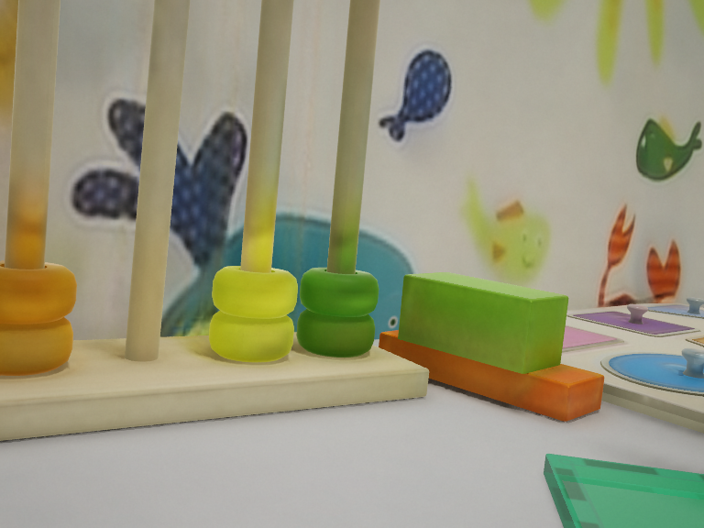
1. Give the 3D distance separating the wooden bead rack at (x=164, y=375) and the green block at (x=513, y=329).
Around 12.0 cm
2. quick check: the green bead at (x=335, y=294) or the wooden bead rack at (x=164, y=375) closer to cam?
The wooden bead rack
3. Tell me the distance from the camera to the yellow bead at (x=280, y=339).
Around 23.7 cm
